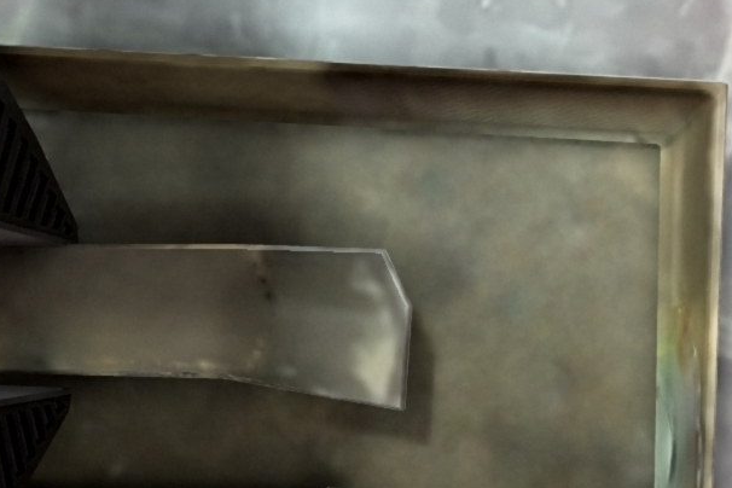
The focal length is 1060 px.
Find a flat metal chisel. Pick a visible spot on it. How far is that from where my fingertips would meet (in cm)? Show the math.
Where the fingertips would meet: at (3, 315), depth ≈ 20.1 cm
Flat metal chisel: at (152, 296), depth ≈ 19.5 cm
Ahead = object depth - fingertip depth = 19.5 - 20.1 = -0.6 cm
Right of the fingertips ≈ 3.0 cm
Down from the fingertips ≈ -0.3 cm
Distance = √(ahead² + right² + down²) = √((-0.6)² + 3.0² + (-0.3)²) = 3.1 cm
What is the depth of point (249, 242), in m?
0.22
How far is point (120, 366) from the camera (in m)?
0.20
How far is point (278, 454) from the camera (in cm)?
22.0
